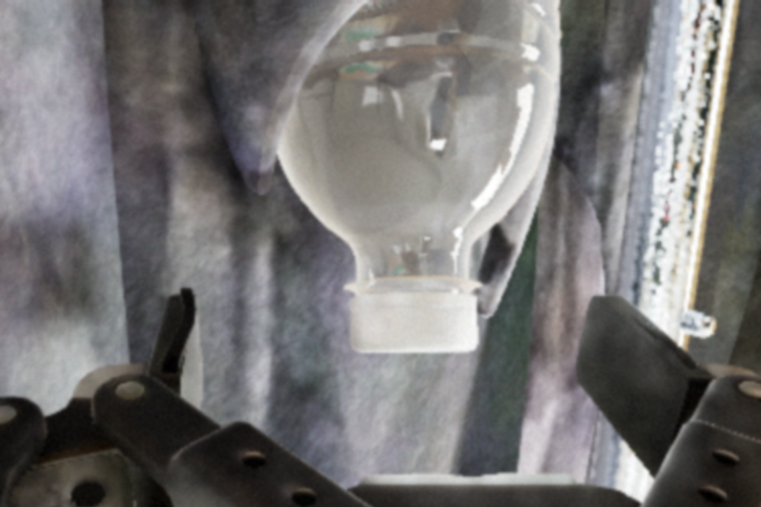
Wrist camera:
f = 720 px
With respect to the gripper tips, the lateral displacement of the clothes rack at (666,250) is 99 mm right.
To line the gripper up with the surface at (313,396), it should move 16 mm left and 29 mm down.
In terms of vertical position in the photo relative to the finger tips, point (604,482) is further down.
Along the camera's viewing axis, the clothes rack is 228 mm out.
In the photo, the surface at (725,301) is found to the right of the gripper.
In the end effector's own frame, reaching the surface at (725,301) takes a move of 201 mm right, 77 mm down and 164 mm forward.
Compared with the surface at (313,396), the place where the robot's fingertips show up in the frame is higher.
